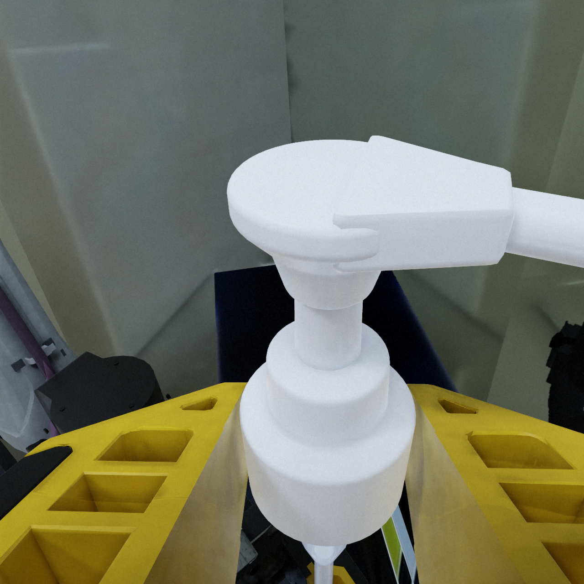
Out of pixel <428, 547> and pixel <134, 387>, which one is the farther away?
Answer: Pixel <134, 387>
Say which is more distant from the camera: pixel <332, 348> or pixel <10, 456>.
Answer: Pixel <10, 456>
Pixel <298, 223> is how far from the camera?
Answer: Around 4.9 cm
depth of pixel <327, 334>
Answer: Around 6.7 cm
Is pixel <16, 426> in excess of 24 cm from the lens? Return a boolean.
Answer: True
